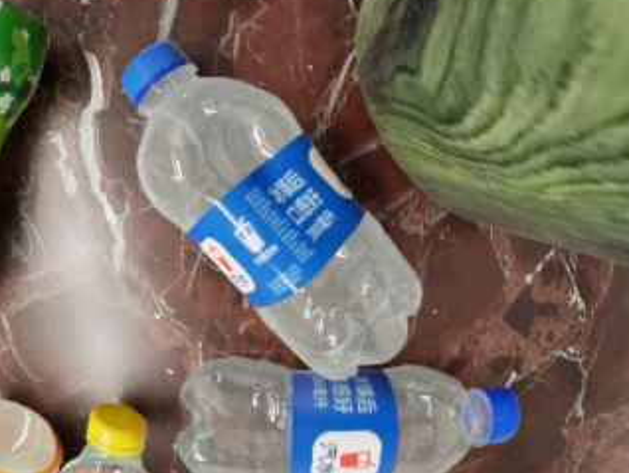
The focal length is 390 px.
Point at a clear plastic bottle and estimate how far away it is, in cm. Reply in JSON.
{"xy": [254, 222], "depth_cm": 12.6}
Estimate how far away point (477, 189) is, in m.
0.125
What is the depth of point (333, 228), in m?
0.138
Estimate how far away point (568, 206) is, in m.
0.080
